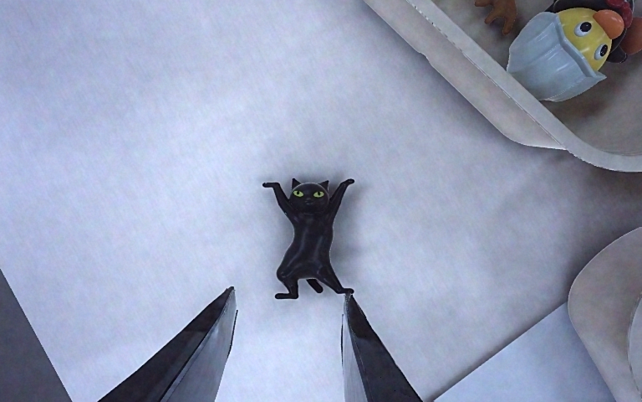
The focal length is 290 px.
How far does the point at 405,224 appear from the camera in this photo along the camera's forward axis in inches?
5.79

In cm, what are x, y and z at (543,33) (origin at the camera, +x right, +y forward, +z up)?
(8.6, 11.3, 6.4)

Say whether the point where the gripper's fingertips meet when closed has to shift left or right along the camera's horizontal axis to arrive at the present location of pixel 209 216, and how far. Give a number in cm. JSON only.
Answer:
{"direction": "left", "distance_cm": 4.5}

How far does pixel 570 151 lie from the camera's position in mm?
98

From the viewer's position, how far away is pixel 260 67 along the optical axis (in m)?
0.148

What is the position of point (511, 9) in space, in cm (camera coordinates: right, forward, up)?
(8.5, 13.2, 8.6)

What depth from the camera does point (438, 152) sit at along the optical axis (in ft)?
0.481

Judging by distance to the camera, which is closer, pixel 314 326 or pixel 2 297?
pixel 314 326

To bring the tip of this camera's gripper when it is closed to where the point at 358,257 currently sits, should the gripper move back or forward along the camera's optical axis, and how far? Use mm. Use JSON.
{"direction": "forward", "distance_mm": 42}

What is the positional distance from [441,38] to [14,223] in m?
0.220

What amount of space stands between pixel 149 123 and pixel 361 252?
12.6 centimetres

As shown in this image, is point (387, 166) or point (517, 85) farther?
point (387, 166)

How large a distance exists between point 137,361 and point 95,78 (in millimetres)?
145

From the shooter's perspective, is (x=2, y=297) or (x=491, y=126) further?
(x=2, y=297)

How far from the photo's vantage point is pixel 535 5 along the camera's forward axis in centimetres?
14.3

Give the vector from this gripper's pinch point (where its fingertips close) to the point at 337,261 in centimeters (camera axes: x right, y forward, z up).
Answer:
(1.9, 4.2, 0.6)

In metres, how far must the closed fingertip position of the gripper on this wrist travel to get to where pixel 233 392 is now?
0.081

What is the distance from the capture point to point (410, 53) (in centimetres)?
14.7

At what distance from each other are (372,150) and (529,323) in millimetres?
117

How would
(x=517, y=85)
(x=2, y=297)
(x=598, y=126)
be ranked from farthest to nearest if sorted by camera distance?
(x=2, y=297)
(x=598, y=126)
(x=517, y=85)

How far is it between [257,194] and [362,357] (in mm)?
95

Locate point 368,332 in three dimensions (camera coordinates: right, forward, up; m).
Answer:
(0.014, 0.084, -0.038)

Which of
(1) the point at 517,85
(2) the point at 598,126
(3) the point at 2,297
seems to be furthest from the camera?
(3) the point at 2,297

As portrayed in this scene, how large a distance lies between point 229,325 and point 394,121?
11.6cm

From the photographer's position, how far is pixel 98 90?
149 millimetres

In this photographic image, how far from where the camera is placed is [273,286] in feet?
0.486

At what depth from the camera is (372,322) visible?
0.148 metres
